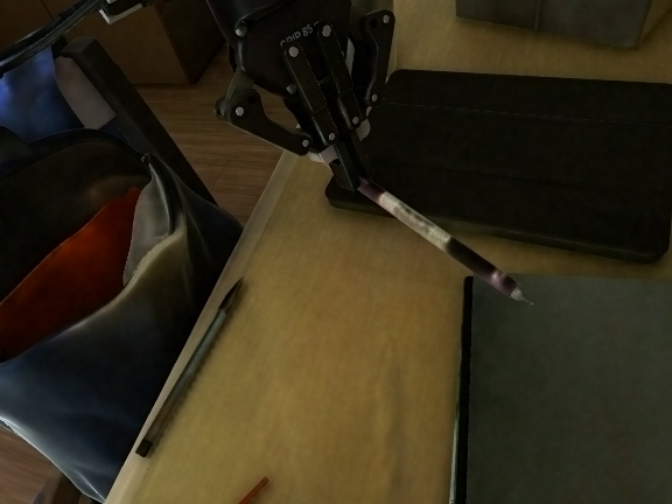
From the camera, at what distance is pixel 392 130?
47.5cm

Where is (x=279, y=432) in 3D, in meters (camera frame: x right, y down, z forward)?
(-0.037, 0.117, 0.329)

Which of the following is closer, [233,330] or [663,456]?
[663,456]

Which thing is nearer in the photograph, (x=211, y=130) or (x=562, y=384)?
(x=562, y=384)

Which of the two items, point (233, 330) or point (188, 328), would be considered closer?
point (233, 330)

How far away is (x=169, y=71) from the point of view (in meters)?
1.997

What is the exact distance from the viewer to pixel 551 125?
17.38 inches

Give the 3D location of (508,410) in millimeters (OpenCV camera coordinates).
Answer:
(97, 89, 294)

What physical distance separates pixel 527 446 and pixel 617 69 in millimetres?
380

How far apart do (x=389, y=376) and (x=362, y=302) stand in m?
0.061

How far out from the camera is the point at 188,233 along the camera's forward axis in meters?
0.416

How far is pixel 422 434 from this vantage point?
1.030 ft

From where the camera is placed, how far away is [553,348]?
31.3 cm

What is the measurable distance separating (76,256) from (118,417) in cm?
15.7

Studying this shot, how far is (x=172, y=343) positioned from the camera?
0.413 metres

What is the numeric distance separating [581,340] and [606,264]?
3.15 inches

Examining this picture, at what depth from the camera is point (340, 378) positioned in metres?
0.345
